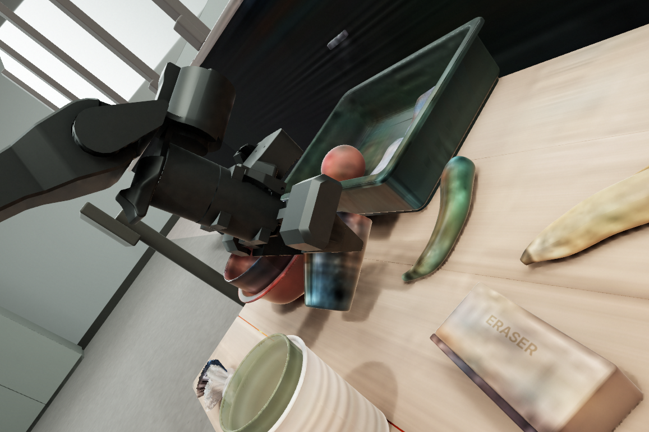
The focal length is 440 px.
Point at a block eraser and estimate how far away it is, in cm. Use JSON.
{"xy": [581, 404], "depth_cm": 22.7}
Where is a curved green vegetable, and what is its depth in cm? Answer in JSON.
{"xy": [460, 170], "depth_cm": 46.0}
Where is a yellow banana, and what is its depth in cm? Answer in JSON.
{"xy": [620, 199], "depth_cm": 29.0}
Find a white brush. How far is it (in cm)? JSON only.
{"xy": [219, 375], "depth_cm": 60.9}
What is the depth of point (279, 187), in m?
0.411
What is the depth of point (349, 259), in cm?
44.6
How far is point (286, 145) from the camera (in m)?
0.422
